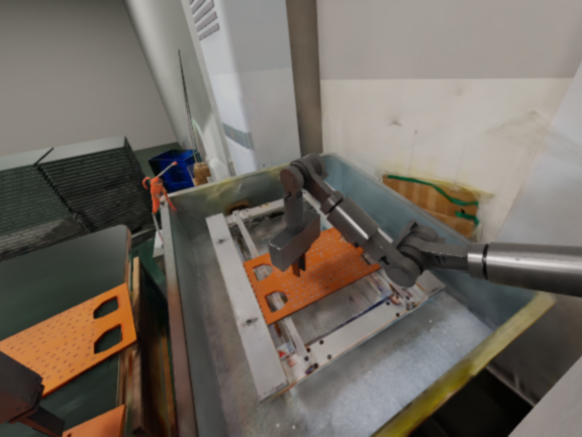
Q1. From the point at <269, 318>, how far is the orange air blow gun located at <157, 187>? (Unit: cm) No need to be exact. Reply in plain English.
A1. The Euclidean distance from the point at <269, 318> to the orange air blow gun located at <157, 187> measures 63cm.

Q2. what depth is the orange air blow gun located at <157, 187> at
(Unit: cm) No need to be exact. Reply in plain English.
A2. Relative to the camera, the orange air blow gun located at <157, 187> sits at a depth of 88cm.

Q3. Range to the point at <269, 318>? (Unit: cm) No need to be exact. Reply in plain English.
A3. From the viewpoint of this photo, the point at <269, 318> is 64cm away.

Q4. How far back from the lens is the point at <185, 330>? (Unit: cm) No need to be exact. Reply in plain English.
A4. The distance from the camera to the point at <185, 330> is 55cm.

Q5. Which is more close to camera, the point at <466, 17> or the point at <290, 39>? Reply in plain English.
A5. Comparing how far the point at <466, 17> and the point at <290, 39> are from the camera, the nearer is the point at <466, 17>.

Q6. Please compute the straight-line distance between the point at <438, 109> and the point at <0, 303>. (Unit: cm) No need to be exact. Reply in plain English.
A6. From the point at <438, 109> to the point at <0, 303> it is 157cm.

